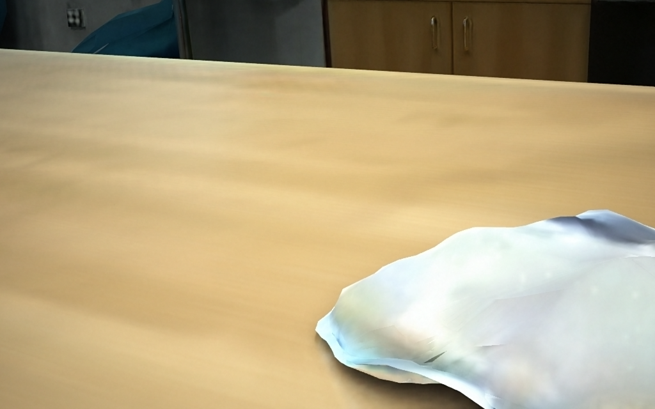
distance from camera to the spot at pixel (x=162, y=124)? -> 51.8 cm.
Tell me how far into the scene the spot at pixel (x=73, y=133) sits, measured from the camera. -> 51.4 cm.
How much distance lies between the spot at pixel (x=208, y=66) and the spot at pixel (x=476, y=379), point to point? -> 48.0 cm.
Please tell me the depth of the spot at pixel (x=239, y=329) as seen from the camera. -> 28.2 cm.
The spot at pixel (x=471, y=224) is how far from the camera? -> 34.6 cm.
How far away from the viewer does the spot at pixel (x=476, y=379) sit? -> 22.6 cm.
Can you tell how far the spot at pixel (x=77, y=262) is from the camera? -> 34.0 cm.
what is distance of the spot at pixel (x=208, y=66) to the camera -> 66.1 cm.
